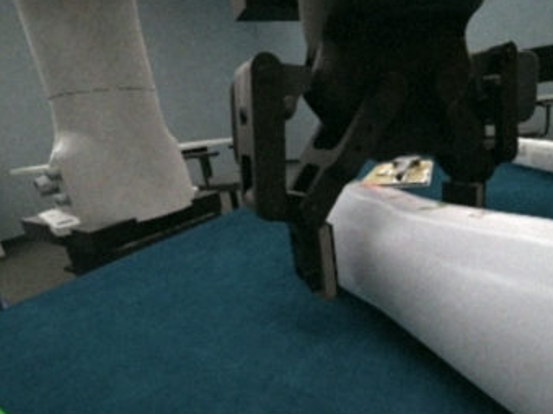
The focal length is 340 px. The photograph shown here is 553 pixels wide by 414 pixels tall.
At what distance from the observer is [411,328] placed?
0.127 m

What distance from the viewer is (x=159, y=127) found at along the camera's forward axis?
423 mm

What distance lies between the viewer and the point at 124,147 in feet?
1.281

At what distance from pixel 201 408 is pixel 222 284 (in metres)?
0.111

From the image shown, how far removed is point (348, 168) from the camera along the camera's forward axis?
132 mm

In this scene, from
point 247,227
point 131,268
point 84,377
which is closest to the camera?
point 84,377

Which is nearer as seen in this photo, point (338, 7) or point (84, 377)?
point (338, 7)

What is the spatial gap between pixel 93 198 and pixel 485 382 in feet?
1.303

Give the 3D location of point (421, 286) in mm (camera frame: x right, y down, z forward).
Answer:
(53, 29, 115)

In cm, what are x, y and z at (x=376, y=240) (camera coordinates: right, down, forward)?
(4.5, 1.5, 14.5)

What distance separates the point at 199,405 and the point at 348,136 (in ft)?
0.405

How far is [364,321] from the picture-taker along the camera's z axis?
0.552 ft

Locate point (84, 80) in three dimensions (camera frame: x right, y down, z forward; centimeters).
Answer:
(-19.1, -12.6, 37.1)

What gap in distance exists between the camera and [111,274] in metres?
0.297

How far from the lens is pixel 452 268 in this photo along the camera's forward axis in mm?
104

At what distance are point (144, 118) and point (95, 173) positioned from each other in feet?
0.265

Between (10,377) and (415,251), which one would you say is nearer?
(415,251)

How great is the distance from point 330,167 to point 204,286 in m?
0.152

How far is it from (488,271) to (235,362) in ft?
0.385

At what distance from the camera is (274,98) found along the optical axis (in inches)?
4.81

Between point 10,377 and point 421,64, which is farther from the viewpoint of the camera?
point 10,377

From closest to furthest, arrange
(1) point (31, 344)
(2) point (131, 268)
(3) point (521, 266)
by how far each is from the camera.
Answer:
(3) point (521, 266), (1) point (31, 344), (2) point (131, 268)

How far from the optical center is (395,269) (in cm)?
12.9
